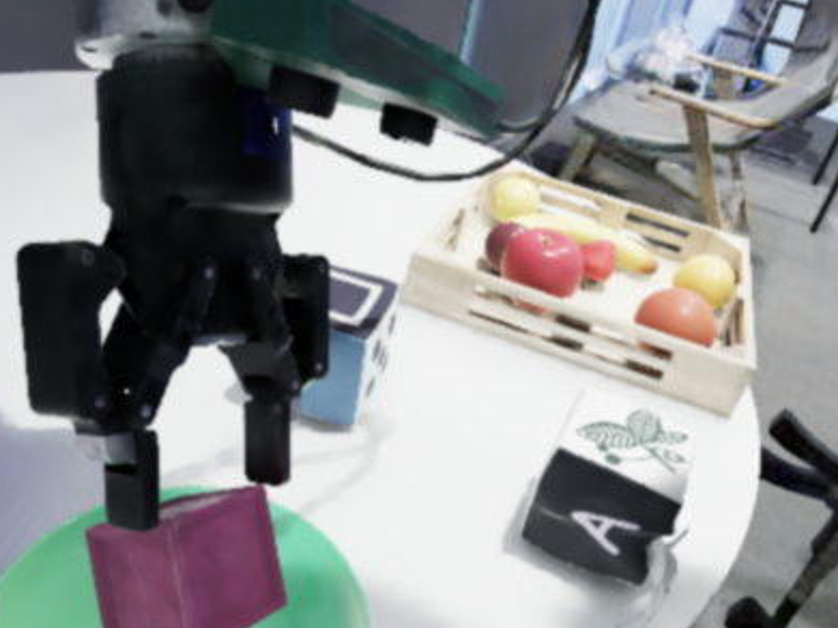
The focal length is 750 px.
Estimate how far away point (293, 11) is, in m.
0.204
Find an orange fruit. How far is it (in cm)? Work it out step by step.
Location: (673, 310)
Endpoints: (643, 301), (717, 325)
Span in the image = √((717 - 643)² + (325 - 301)²) = 78 px
True span ≈ 6.4 cm
Depth = focal length · true span / span in the image = 750 · 6.4 / 78 = 61.5 cm
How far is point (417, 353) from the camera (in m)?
0.626
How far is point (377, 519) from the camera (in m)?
0.471
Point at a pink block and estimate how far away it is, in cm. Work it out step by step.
Location: (138, 586)
Endpoints: (96, 593), (279, 560)
Span in the image = √((279 - 96)² + (593 - 560)²) = 186 px
True span ≈ 7.4 cm
Depth = focal length · true span / span in the image = 750 · 7.4 / 186 = 29.8 cm
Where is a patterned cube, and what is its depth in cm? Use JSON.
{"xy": [617, 512], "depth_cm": 43.2}
